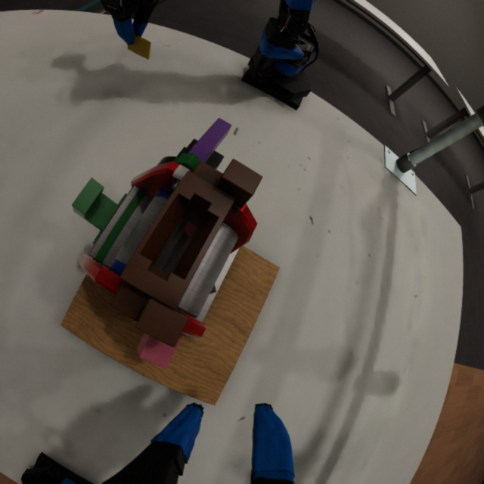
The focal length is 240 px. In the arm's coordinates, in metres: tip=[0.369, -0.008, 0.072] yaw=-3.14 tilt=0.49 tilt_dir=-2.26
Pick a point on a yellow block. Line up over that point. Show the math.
Yellow block: at (141, 48)
Where the gripper would land: (202, 367)
Gap right in the picture ≈ -0.109 m
Gap up in the picture ≈ 0.356 m
Picture right, in the arm's axes = (cos(yaw), sin(yaw)) = (cos(-3.14), sin(-3.14)) = (-1.000, -0.002)
Picture up, in the arm's axes = (-sin(yaw), cos(yaw)) = (0.002, -1.000)
Move = gap right × picture right + gap up × picture up = -0.109 × (-1.000, -0.002) + 0.356 × (0.002, -1.000) = (0.110, -0.356) m
New position = tip + move = (0.369, -0.008) + (0.110, -0.356) = (0.479, -0.364) m
Distance to move = √(0.110² + (-0.356)²) = 0.373 m
Lined up before the move (within 0.02 m)? 0.373 ≥ 0.02, so no
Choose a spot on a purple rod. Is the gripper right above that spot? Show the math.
Purple rod: at (203, 151)
Where the gripper would land: (202, 367)
Gap right in the picture ≈ -0.019 m
Gap up in the picture ≈ 0.139 m
Picture right, in the arm's axes = (cos(yaw), sin(yaw)) = (cos(-3.14), sin(-3.14)) = (-1.000, -0.002)
Picture up, in the arm's axes = (-sin(yaw), cos(yaw)) = (0.002, -1.000)
Move = gap right × picture right + gap up × picture up = -0.019 × (-1.000, -0.002) + 0.139 × (0.002, -1.000) = (0.019, -0.139) m
New position = tip + move = (0.369, -0.008) + (0.019, -0.139) = (0.388, -0.147) m
Distance to move = √(0.019² + (-0.139)²) = 0.140 m
Lined up (within 0.02 m)? 0.140 ≥ 0.02, so no
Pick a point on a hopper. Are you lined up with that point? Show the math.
Hopper: at (187, 201)
Where the gripper would land: (202, 367)
Gap right in the picture ≈ -0.027 m
Gap up in the picture ≈ 0.101 m
Picture right, in the arm's axes = (cos(yaw), sin(yaw)) = (cos(-3.14), sin(-3.14)) = (-1.000, -0.002)
Picture up, in the arm's axes = (-sin(yaw), cos(yaw)) = (0.002, -1.000)
Move = gap right × picture right + gap up × picture up = -0.027 × (-1.000, -0.002) + 0.101 × (0.002, -1.000) = (0.027, -0.101) m
New position = tip + move = (0.369, -0.008) + (0.027, -0.101) = (0.396, -0.109) m
Distance to move = √(0.027² + (-0.101)²) = 0.105 m
Lined up (within 0.02 m)? 0.105 ≥ 0.02, so no
